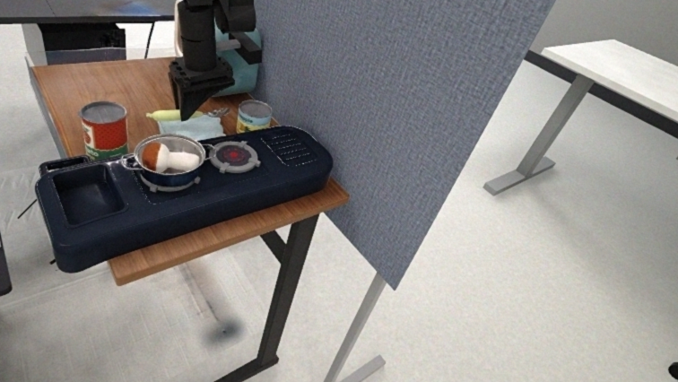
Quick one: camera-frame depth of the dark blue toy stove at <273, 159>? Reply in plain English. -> 0.710 m or so.
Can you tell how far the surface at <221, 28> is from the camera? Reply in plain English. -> It's roughly 0.666 m from the lens.
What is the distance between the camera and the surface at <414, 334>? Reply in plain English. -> Its depth is about 1.396 m.
